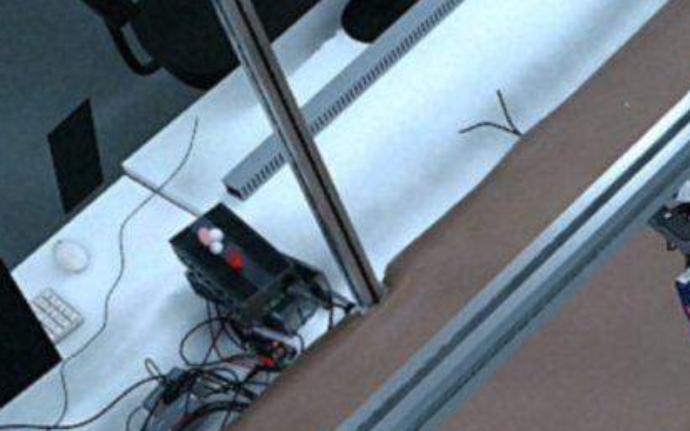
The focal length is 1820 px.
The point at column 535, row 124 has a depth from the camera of 11.1 feet.
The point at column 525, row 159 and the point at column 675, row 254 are 1.3 feet apart.
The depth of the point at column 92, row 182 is 12.2 feet.
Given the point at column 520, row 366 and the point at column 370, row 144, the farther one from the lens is the point at column 370, row 144.
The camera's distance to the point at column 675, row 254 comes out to 10.0 feet.
